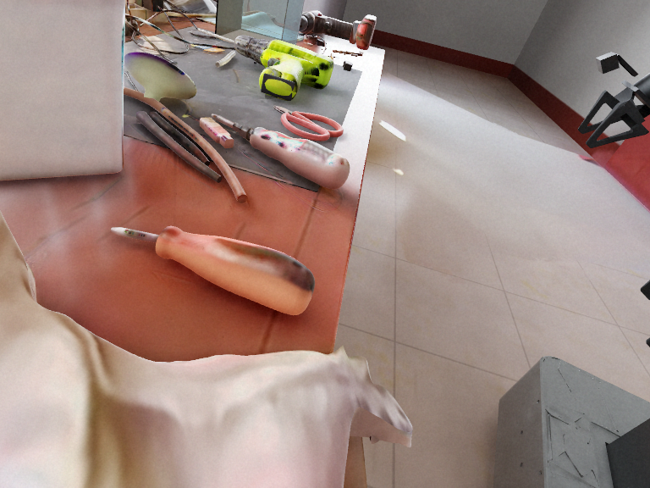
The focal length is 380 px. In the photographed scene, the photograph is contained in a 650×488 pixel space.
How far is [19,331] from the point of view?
140 mm

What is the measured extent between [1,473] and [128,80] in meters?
0.500

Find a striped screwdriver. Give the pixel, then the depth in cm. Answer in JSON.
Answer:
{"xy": [325, 163], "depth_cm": 35.5}

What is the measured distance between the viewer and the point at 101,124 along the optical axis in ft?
0.890

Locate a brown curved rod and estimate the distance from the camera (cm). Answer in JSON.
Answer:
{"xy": [152, 102], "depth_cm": 41.9}

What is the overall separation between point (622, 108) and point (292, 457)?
2.638 feet

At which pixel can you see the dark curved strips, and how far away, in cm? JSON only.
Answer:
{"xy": [201, 163], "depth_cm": 34.2}

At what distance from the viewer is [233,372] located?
0.182m

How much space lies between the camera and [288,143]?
0.379 m

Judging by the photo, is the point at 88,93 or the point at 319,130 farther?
the point at 319,130

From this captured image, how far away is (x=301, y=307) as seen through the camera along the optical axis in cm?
21.9

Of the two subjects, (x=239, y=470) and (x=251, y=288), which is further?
(x=251, y=288)

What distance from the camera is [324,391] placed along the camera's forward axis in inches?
7.61

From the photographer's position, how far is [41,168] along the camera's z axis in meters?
0.268

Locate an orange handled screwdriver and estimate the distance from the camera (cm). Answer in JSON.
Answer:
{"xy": [257, 275], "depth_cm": 21.6}

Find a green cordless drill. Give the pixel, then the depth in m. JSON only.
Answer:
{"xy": [269, 54], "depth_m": 0.628}

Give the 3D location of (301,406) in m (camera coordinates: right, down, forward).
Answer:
(-0.012, 0.076, 0.177)

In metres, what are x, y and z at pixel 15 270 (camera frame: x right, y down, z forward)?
(-0.143, 0.012, 0.157)

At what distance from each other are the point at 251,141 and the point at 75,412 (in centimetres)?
32.5

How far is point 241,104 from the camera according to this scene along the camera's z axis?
0.510m

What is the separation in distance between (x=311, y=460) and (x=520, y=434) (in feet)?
3.010

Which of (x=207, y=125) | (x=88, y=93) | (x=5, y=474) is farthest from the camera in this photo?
(x=207, y=125)
